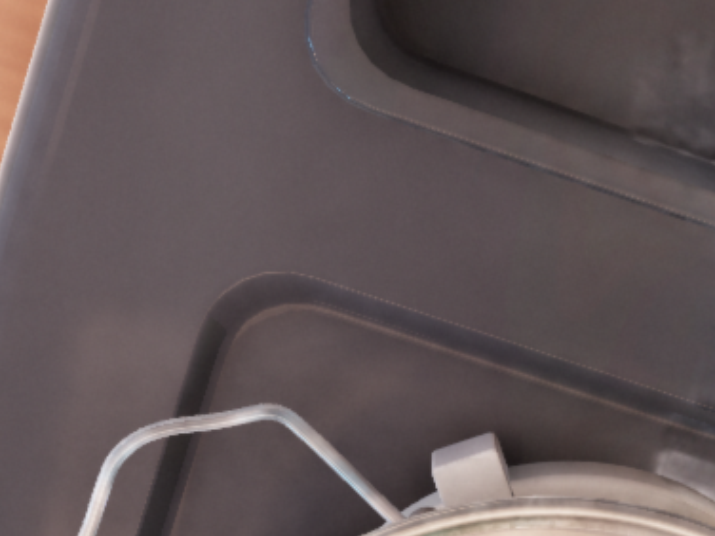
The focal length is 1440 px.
does pixel (445, 535) sit closer to the lens than pixel (649, 489) does
Answer yes or no.
Yes
does pixel (284, 29) sit closer to the lens than pixel (430, 37) does
Answer yes or no.
Yes
If I'm looking through this camera, how far away is pixel (714, 411)?
19.0 cm
